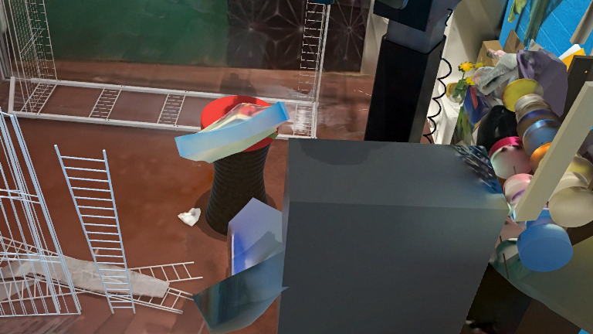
Q1. Are the camera and the spot at pixel (90, 264) separated by more than 400 cm?
[A] Yes
[B] No
A1. B

Q2. The spot at pixel (414, 81) or the spot at pixel (460, 74): which one is nearer the camera?
[A] the spot at pixel (414, 81)
[B] the spot at pixel (460, 74)
A2. A

Q3. what's the gap in depth from the spot at pixel (538, 74) to the spot at pixel (212, 222)
[A] 6 cm
[B] 41 cm
[C] 21 cm
[D] 11 cm
A3. B

Q4. Between the spot at pixel (212, 222) and the spot at pixel (414, 81), how far is it?
[A] 51 cm
[B] 90 cm
A4. B

